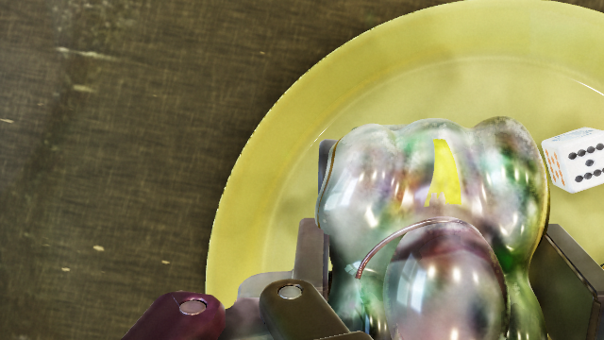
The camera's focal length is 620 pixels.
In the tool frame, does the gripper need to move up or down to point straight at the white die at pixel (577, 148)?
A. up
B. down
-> A.
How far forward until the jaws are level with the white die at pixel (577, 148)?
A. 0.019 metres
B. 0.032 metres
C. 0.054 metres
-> B.
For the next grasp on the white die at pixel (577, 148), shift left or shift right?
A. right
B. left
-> A.
